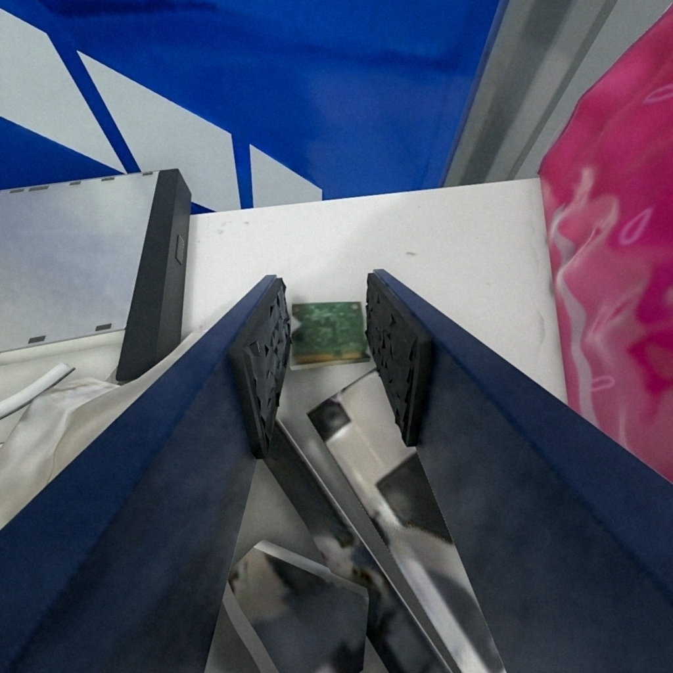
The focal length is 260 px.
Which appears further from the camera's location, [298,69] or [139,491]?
[298,69]

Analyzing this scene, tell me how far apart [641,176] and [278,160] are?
0.535 ft

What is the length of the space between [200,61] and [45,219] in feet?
0.33

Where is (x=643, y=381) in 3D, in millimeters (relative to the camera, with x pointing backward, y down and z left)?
(-64, 11, -77)

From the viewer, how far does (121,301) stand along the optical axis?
0.302ft

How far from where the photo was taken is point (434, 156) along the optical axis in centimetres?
16.9

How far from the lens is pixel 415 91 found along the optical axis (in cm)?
13.8

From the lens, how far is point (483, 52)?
128 millimetres

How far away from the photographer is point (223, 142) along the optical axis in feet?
0.47

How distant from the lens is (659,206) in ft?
0.24

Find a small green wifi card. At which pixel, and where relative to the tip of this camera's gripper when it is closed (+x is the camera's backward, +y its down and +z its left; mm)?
(325,323), offset (-6, 5, 1)

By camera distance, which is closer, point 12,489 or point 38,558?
point 38,558

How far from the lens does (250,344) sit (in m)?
0.05

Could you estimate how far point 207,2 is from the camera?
0.10 metres

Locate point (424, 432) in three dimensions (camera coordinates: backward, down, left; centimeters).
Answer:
(-4.7, 1.8, -1.6)

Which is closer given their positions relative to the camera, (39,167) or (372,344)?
(372,344)

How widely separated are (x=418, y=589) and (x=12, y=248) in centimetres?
18.8

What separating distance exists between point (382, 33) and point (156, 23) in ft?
0.32
